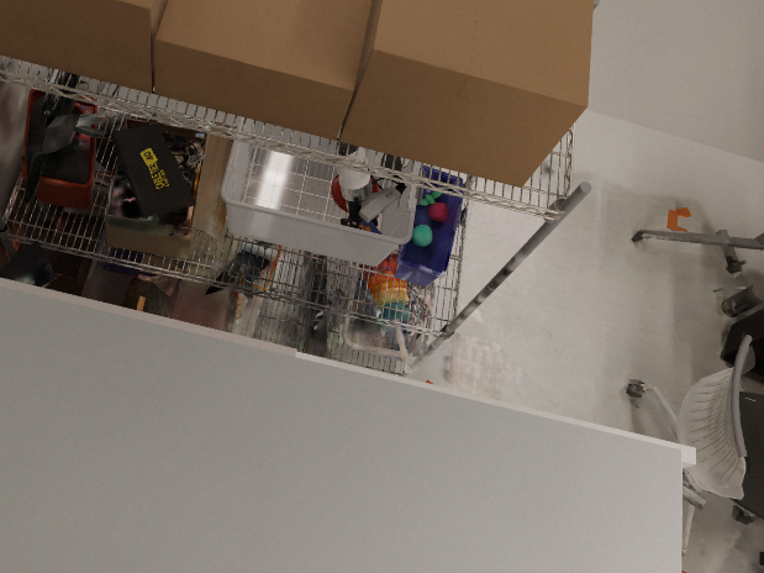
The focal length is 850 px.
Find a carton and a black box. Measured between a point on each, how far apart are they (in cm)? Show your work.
Carton: at (242, 37), depth ≈ 159.0 cm
Black box: at (136, 151), depth ≈ 226.4 cm
Offset in the image plane ≈ 37.7 cm
Depth offset = 226.4 − 159.0 = 67.4 cm
Distance = √(offset in the image plane² + depth offset²) = √(37.7² + 67.4²) = 77.2 cm
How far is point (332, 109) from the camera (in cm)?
165.1
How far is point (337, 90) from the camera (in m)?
1.595
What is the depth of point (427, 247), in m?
2.621
